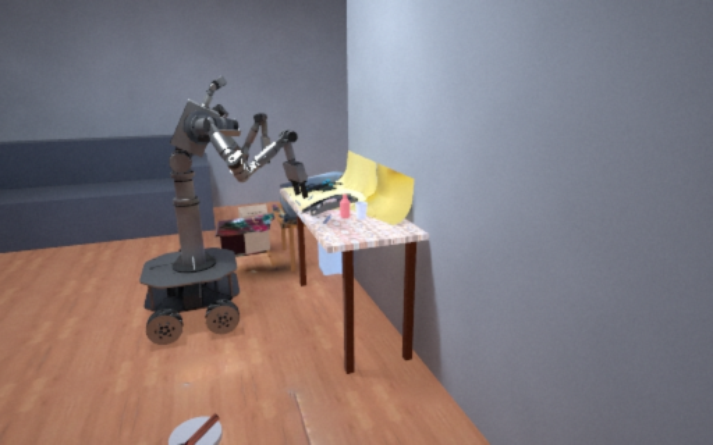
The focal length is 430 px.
The picture puts the wooden chair at <283, 225> at a depth of ten feet.
Of the spot at pixel <401, 177> and the yellow backdrop sheet at <365, 182>, the one with the larger depth is the yellow backdrop sheet at <365, 182>.
Taking depth into account, the black curved shell at <333, 202> and the spot at pixel <202, 110> are three feet apart.
The camera sees the spot at pixel <184, 130> at a depth of seven feet.
Taking depth into account, the wooden chair at <283, 225> and the spot at pixel <376, 209> are three feet apart.
From where the picture was taken, the black curved shell at <333, 202> is about eight feet away.
